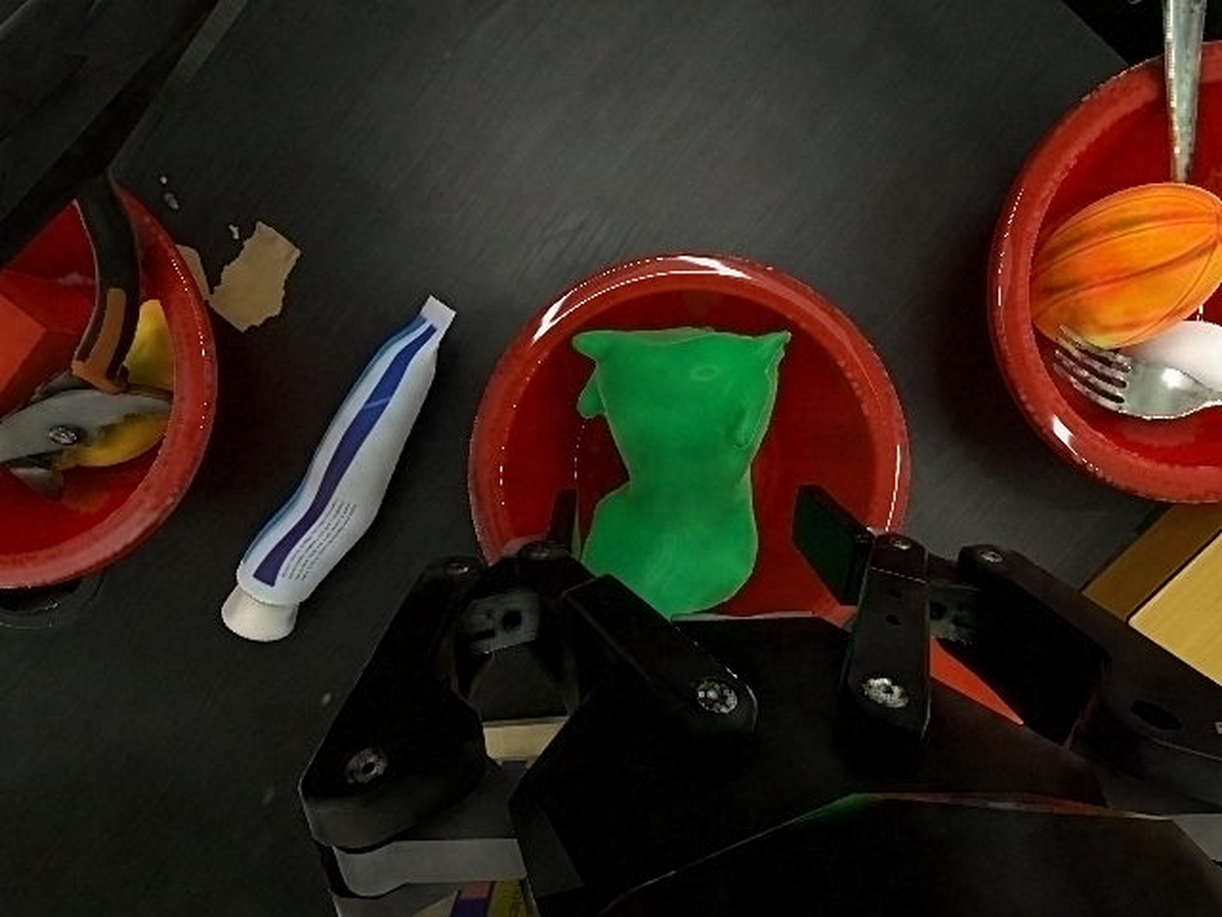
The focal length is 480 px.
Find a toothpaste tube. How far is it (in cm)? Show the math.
Position in the image: (285, 541)
Opposite edges: (266, 603), (454, 312)
Size in the image = √((454 - 266)² + (603 - 312)²) = 346 px
Actual size ≈ 15.4 cm
Depth = focal length · actual size / size in the image = 480 · 15.4 / 346 = 21.4 cm
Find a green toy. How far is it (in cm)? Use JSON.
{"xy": [655, 547], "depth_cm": 17.9}
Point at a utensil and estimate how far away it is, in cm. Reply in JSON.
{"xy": [1148, 398], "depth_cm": 20.4}
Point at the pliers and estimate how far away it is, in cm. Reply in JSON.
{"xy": [54, 409], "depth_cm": 19.7}
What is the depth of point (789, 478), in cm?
23.5
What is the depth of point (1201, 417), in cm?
22.1
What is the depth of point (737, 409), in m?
0.15
